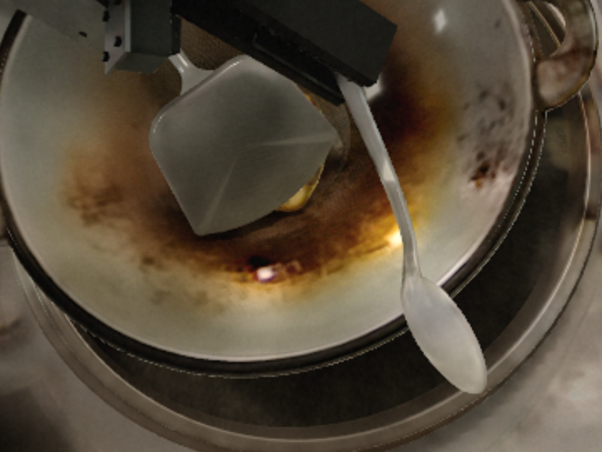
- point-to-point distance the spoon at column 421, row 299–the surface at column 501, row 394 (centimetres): 27.1
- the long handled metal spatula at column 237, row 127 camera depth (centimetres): 63.1
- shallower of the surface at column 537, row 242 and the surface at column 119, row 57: surface at column 119, row 57
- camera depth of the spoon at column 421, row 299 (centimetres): 39.8
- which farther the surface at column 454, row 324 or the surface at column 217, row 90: surface at column 217, row 90
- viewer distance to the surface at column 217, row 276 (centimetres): 63.5
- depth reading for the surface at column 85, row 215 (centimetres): 64.1
